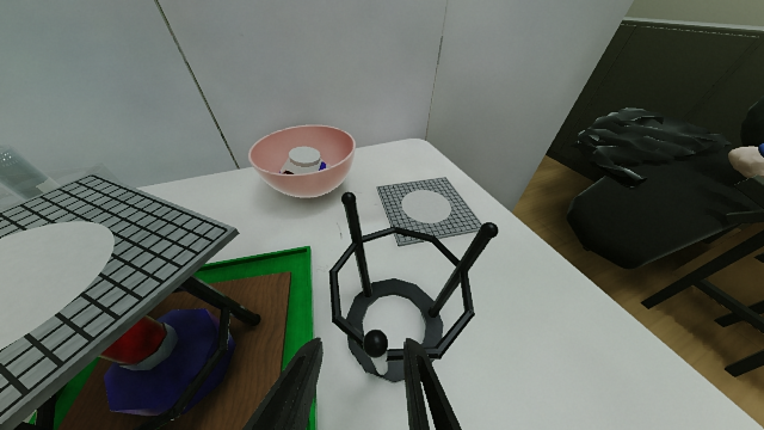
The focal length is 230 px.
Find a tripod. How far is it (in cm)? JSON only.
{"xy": [373, 345], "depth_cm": 9.2}
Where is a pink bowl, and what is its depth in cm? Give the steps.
Location: (262, 155)
Opposite edges: (249, 161), (353, 161)
Apparent size = 353 − 249 = 104 px
Physical size ≈ 14.0 cm
Distance = focal length × physical size ÷ apparent size = 230 × 14.0 ÷ 104 = 31.0 cm
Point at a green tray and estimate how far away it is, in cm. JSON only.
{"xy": [305, 308], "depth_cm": 23.0}
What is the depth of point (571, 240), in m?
1.239
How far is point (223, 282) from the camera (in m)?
0.243
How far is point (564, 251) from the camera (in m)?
1.186
